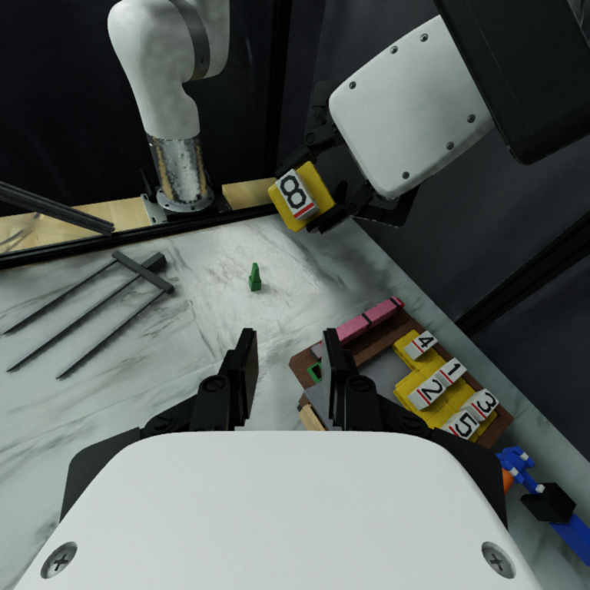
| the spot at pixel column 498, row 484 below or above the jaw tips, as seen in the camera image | below |
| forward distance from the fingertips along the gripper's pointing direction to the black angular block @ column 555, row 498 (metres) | 0.022 |
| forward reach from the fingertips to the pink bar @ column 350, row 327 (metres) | 0.183 |
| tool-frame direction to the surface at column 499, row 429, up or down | down |
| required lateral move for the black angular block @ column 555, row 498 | right |
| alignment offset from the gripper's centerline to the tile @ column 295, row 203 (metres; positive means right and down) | (0.003, -0.078) |
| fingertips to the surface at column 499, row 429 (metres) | 0.333 |
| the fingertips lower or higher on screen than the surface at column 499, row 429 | higher |
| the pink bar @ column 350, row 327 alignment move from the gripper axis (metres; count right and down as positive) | (0.079, 0.083) |
